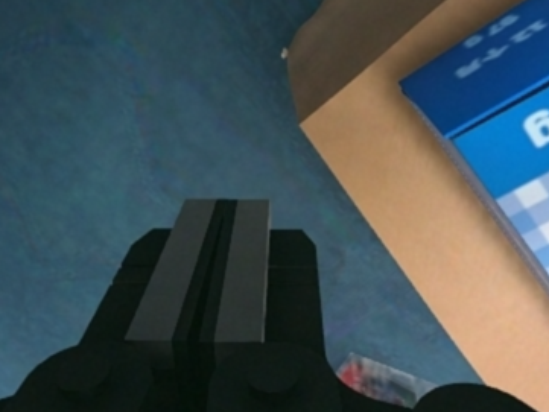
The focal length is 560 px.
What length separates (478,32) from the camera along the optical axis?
0.152 m

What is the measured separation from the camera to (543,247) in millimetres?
132

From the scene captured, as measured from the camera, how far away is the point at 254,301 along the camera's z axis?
0.065 m

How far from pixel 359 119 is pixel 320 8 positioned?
0.153m

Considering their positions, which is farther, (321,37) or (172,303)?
(321,37)

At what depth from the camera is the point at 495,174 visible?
0.407 feet

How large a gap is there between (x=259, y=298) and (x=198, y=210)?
0.97 inches

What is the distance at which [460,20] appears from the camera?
6.08 inches

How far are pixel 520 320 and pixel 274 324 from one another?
0.158 meters

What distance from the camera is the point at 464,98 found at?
0.129 metres

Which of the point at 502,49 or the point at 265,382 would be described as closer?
the point at 265,382

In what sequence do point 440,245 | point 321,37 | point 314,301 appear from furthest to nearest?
point 321,37 > point 440,245 > point 314,301

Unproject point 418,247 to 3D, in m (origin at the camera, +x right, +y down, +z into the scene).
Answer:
(0.048, 0.014, 0.186)

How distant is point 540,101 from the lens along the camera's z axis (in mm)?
116

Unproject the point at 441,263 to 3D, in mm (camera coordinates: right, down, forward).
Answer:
(57, 20, 188)

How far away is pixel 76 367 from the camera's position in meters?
0.053

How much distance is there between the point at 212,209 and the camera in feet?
0.283

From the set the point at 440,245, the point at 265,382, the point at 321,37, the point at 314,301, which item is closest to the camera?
the point at 265,382

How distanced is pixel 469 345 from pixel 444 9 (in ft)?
0.393

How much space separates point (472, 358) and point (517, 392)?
27mm

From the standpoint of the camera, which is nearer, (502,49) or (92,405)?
(92,405)

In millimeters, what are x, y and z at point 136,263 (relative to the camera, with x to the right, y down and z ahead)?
(-20, 8, 80)

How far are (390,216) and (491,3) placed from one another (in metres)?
0.069
